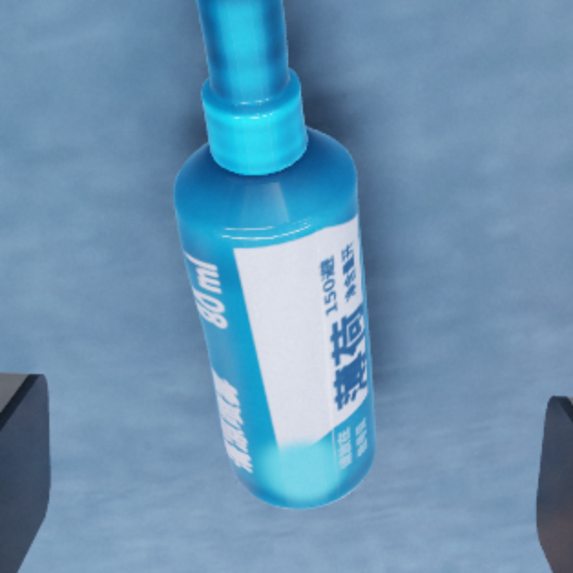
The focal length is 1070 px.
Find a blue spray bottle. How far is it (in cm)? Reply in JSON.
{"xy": [289, 367], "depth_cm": 26.7}
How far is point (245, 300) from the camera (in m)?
0.25
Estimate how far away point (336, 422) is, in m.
0.28
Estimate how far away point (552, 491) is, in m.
0.14
